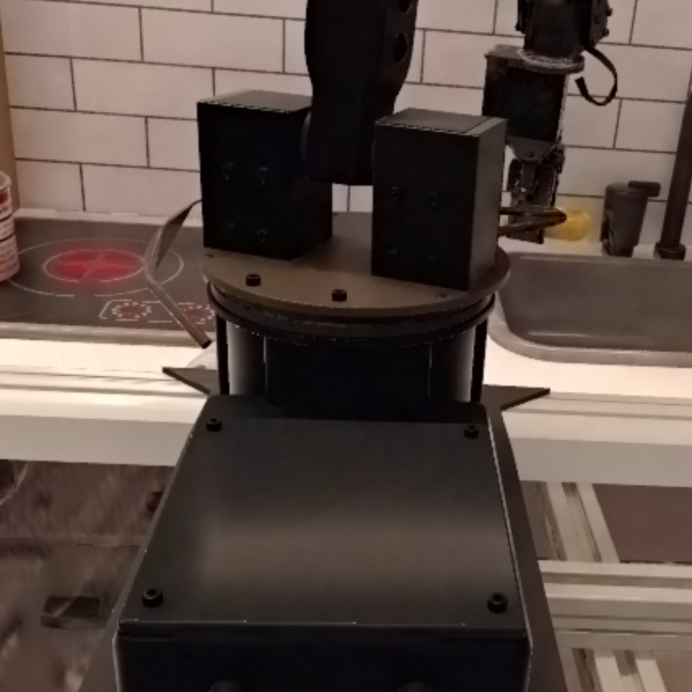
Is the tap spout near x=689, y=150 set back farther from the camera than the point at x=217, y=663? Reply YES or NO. YES.
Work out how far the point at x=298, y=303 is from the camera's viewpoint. 11.1 in.
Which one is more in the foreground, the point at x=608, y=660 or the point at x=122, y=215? The point at x=608, y=660.
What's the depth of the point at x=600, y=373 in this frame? 21.0 in.
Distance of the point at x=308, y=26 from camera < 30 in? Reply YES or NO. YES.
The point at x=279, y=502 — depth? 9.8 in.
